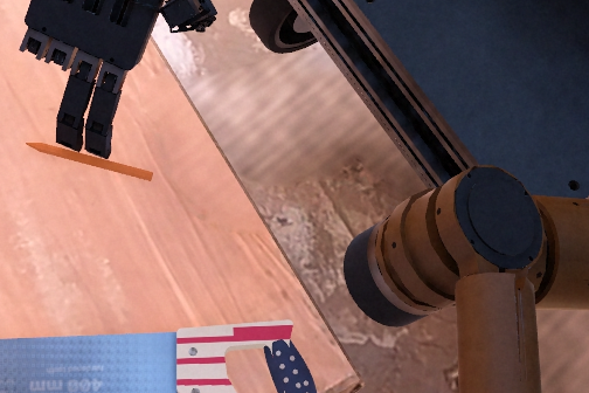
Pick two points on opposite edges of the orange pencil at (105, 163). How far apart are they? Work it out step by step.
True span ≈ 14.9 cm
Endpoints: (25, 143), (151, 176)
Apparent span = √((151 − 25)² + (176 − 143)²) = 130 px
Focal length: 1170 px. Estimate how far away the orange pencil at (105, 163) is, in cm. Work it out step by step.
Distance from the camera = focal length × true span ÷ apparent span = 1170 × 14.9 ÷ 130 = 134.1 cm
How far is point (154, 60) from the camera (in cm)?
138.9
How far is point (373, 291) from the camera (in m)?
0.857
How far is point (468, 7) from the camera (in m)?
1.123
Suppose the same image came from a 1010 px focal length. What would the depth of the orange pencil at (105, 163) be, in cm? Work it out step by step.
Distance from the camera = focal length × true span ÷ apparent span = 1010 × 14.9 ÷ 130 = 115.8 cm
